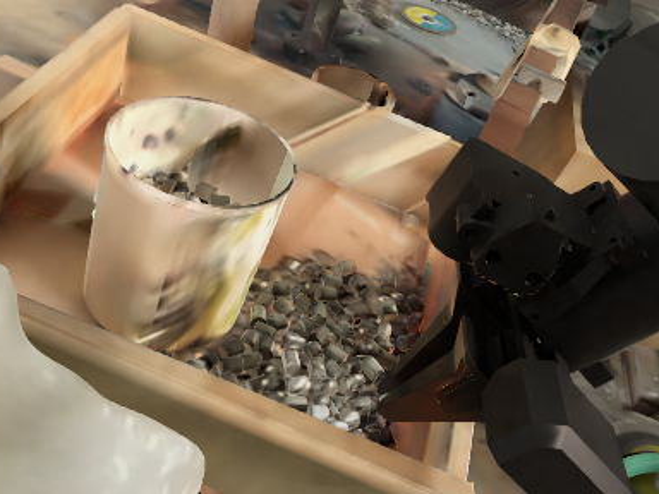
which one is more distant the cutting disc located at <441, 21> or the green handled pliers located at <642, 465>
Reply in plain English.
Answer: The cutting disc is the farther one.
Quick sanity check: the surface at <23, 441> more than 0.2 meters out from the camera? (Y/N)
Answer: Y
The surface at <301, 155> is it farther from camera than the surface at <100, 282>? (Y/N)
Answer: Y
Do you think the surface at <652, 307> or the surface at <395, 410> is closer to the camera? Reply in plain English.
Answer: The nearer one is the surface at <652, 307>.
Estimate the camera's range to the surface at <443, 265>. Reply in plain English.
Answer: Close to 0.605 meters.
Tell me the distance between the cutting disc located at <441, 21> and the surface at <301, 155>. Reply in plain English.
Answer: It comes to 0.439 meters.
